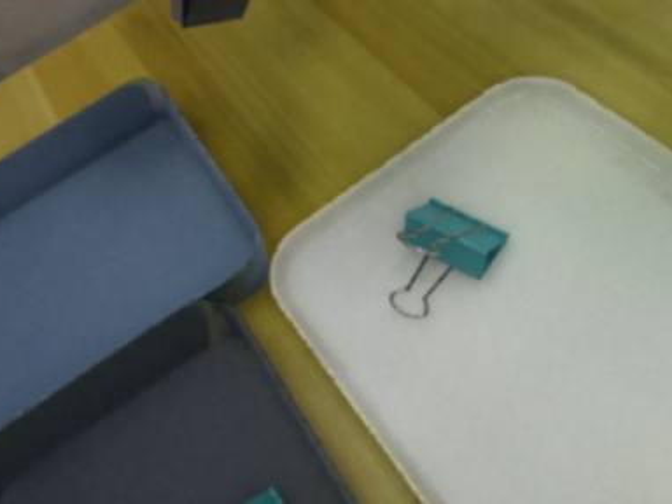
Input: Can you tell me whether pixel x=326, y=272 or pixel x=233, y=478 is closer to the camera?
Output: Pixel x=233, y=478, I think.
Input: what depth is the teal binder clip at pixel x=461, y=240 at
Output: Somewhere near 12.2 in.
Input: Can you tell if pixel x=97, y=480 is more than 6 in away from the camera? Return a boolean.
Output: True
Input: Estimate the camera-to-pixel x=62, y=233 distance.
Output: The depth is 15.7 in.
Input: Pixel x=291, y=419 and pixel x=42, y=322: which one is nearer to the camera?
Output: Pixel x=291, y=419 is nearer.
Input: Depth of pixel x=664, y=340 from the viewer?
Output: I'd estimate 11.3 in.
